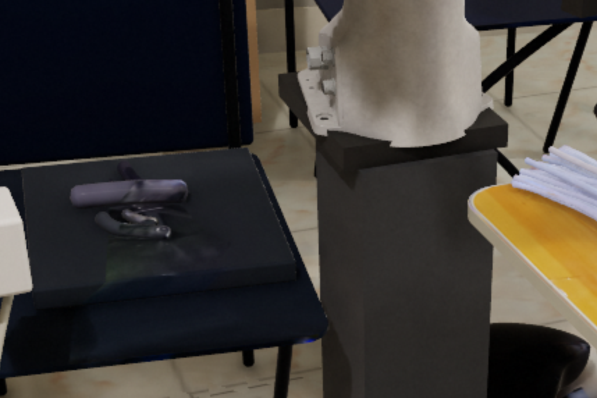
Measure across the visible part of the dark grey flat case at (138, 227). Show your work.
True size ≈ 26.1 cm
Endpoints: (28, 239), (276, 214)
Size in pixels = √((276 − 28)² + (239 − 214)²) = 249 px
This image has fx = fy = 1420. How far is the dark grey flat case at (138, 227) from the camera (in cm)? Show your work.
Depth = focal length × true size ÷ size in pixels = 1420 × 26.1 ÷ 249 = 148.8 cm
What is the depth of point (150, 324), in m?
1.384
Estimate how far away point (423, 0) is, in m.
1.281
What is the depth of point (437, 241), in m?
1.404
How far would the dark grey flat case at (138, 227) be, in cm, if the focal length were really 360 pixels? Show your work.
Depth = focal length × true size ÷ size in pixels = 360 × 26.1 ÷ 249 = 37.7 cm
